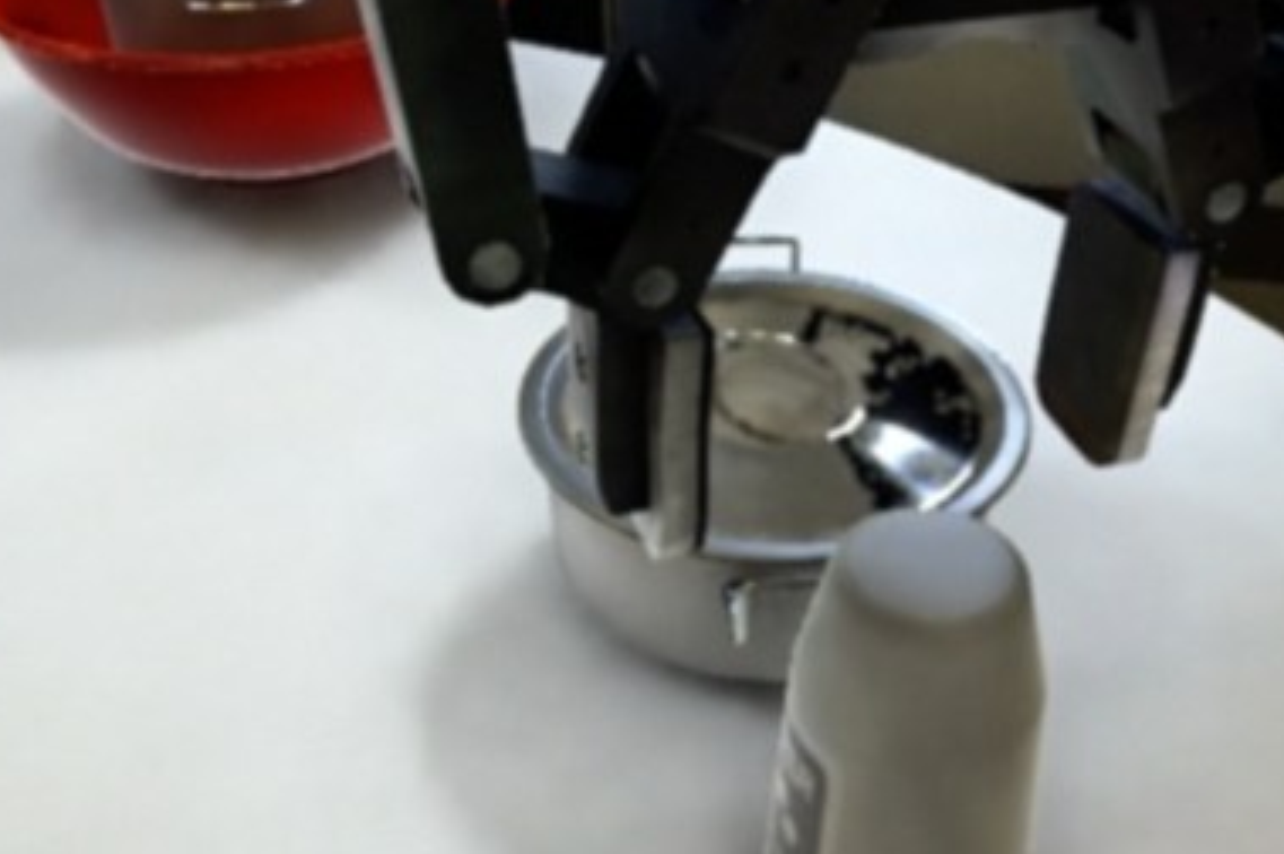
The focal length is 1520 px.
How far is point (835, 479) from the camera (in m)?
0.282
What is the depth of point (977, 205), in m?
0.452
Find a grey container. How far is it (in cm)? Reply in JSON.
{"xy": [936, 777], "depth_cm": 21.0}
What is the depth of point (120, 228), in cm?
43.4
